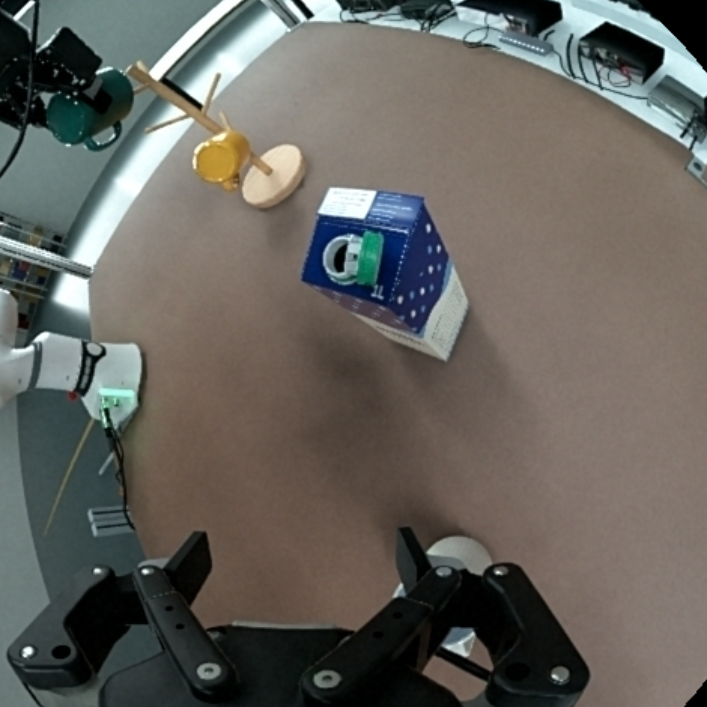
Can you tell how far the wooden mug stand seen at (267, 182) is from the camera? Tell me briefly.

Somewhere near 21.1 inches.

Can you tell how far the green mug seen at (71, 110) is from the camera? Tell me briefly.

Somewhere near 7.1 inches.

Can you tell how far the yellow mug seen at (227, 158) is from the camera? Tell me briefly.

Somewhere near 15.6 inches.

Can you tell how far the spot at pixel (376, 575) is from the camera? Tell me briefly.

Somewhere near 13.5 inches.

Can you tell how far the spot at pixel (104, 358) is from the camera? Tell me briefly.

Somewhere near 21.8 inches.

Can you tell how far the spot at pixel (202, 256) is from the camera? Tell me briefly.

Somewhere near 24.1 inches.

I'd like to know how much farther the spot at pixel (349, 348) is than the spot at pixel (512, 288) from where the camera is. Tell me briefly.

I'd say 3.0 inches.

